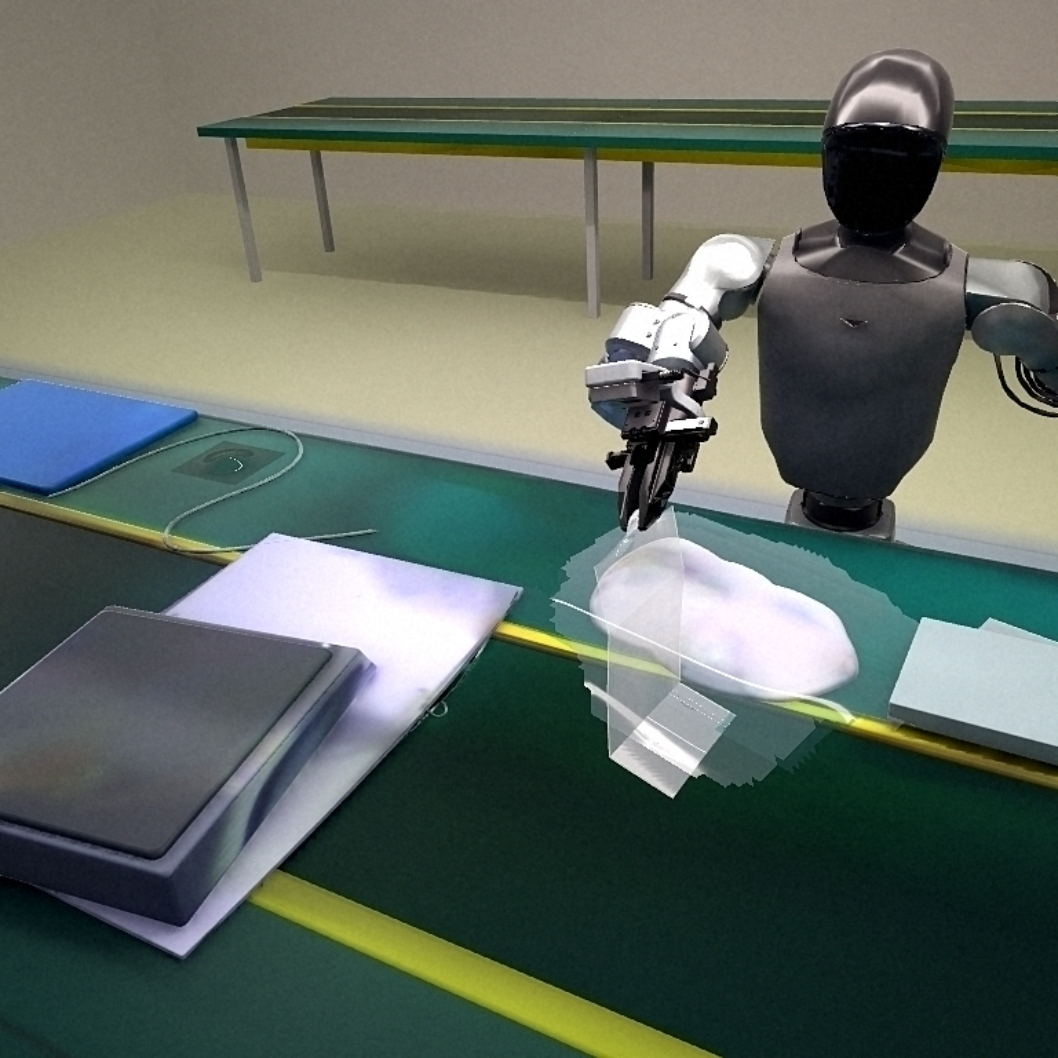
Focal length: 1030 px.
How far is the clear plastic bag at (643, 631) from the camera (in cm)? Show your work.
Actual size ≈ 23.3 cm
Endpoints: (634, 512), (656, 787)
Apparent size = √((656 - 634)² + (787 - 512)²) = 276 px
Distance from the camera = focal length × actual size / apparent size = 1030 × 23.3 / 276 = 87.0 cm
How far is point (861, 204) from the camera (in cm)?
96.4
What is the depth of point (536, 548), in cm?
119.6
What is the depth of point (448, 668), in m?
0.995
